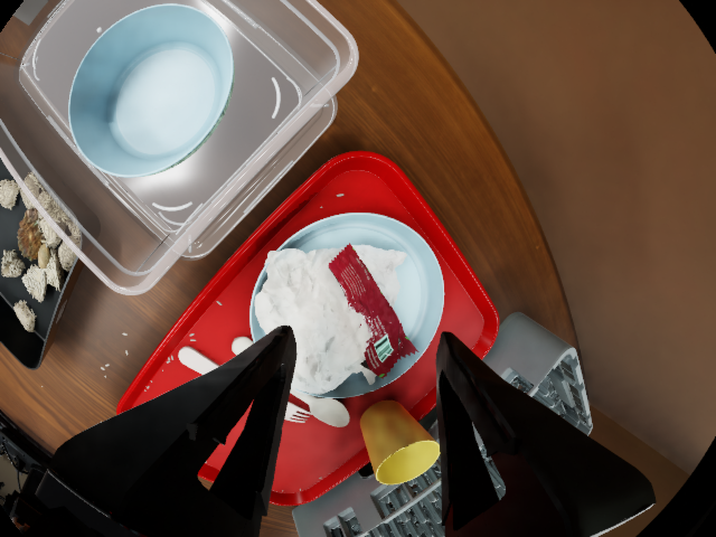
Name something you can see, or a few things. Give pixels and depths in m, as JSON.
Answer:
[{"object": "white utensil", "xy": [200, 366], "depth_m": 0.245}, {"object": "light blue empty bowl", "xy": [156, 119], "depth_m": 0.165}, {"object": "yellow cup", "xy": [401, 462], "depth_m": 0.297}, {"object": "dark red wrapper", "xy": [356, 274], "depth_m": 0.250}]

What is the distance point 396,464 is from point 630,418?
0.697 m

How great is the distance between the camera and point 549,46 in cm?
14.5

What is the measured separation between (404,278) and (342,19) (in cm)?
25.9

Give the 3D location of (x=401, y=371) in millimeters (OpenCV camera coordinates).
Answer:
(46, 110, 299)

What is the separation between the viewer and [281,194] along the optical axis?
23.7cm

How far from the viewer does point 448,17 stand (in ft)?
0.625

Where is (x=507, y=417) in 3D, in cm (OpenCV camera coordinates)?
(2.8, 2.8, 4.5)

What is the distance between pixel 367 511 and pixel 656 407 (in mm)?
590

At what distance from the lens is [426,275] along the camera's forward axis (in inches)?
11.45

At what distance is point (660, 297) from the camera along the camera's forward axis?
212 mm

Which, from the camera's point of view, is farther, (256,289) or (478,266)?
(478,266)

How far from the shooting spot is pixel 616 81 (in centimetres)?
12.1

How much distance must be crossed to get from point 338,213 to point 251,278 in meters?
0.094

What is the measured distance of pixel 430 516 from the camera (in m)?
0.444

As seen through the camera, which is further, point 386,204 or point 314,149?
point 386,204

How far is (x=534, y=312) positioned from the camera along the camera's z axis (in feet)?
1.278
